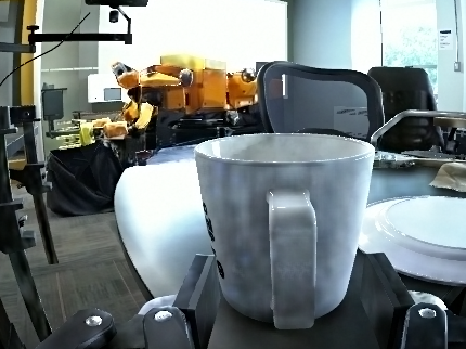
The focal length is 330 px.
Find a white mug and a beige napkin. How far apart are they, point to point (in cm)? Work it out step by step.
White mug: pixel (289, 195), depth ~ 12.3 cm
Beige napkin: pixel (462, 171), depth ~ 41.7 cm
Gap across the image ~ 25.1 cm
Depth gap = 41.7 - 12.3 = 29.4 cm
Total distance = sqrt(gap across the image**2 + depth gap**2) = sqrt(25.1**2 + 29.4**2) = 38.7 cm
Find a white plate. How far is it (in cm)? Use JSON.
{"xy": [453, 255], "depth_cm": 19.9}
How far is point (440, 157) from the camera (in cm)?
100.4
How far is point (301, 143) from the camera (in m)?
0.219
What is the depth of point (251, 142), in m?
0.216
